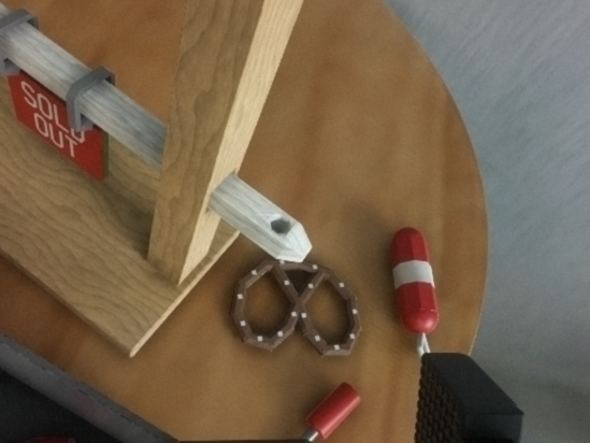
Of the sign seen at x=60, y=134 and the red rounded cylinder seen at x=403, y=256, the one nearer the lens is the sign.
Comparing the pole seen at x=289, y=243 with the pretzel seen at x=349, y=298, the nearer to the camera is the pole.
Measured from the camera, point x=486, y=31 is 49.3 centimeters away.
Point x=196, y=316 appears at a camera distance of 27.3 centimeters.
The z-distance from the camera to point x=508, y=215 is 64.0 centimeters.
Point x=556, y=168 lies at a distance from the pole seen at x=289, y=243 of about 47.1 centimeters.
